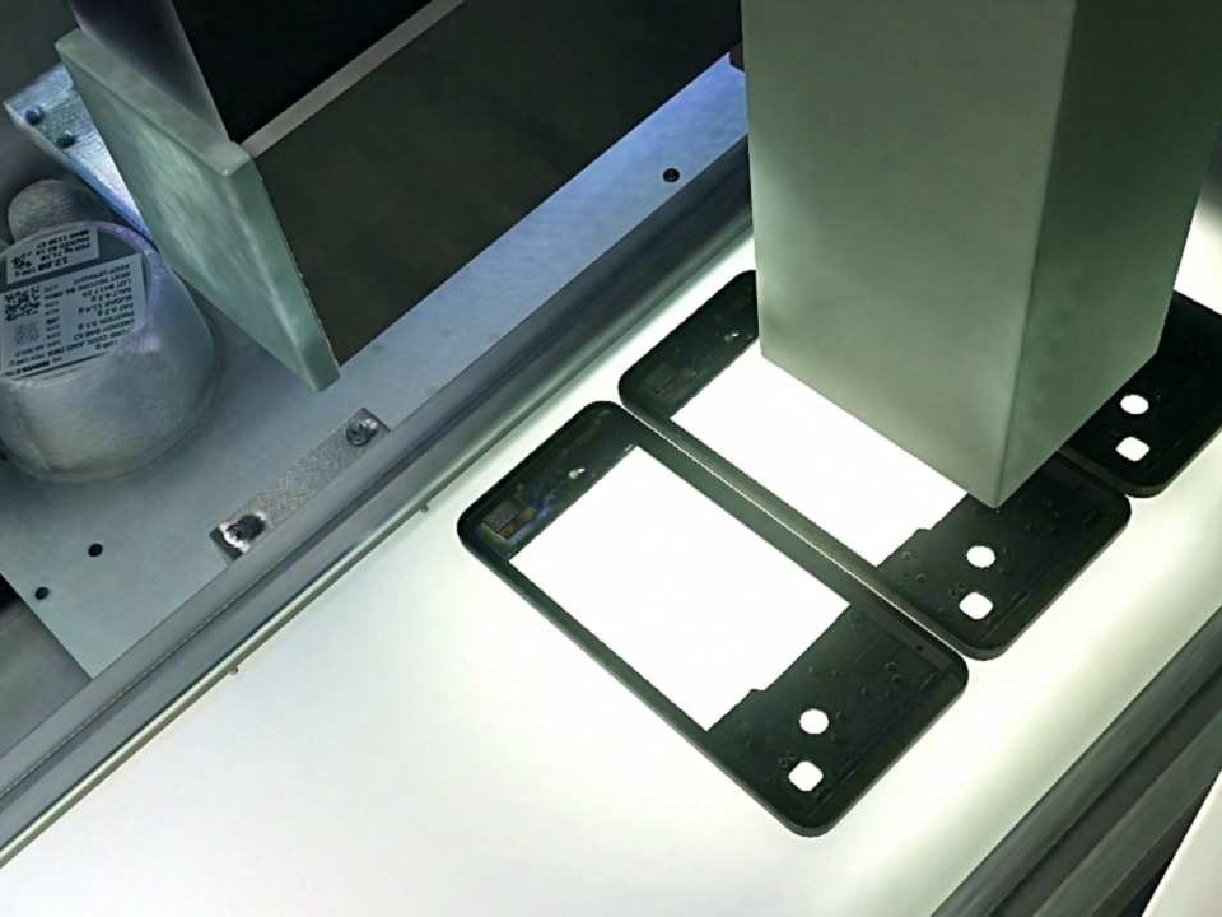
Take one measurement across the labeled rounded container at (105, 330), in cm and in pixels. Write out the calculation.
Real span ≈ 12.5 cm
Edges: (31, 235), (146, 465)
Span in pixels = sqrt((146 - 31)^2 + (465 - 235)^2) = 257 px
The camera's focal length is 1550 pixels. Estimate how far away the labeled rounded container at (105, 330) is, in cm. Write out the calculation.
Distance = focal length * real span / span in pixels = 1550 * 12.5 / 257 = 75.4 cm
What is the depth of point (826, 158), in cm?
38.9
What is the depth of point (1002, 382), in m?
0.394
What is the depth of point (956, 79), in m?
0.334
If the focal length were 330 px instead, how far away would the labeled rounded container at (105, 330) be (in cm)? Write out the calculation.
Distance = focal length * real span / span in pixels = 330 * 12.5 / 257 = 16.1 cm
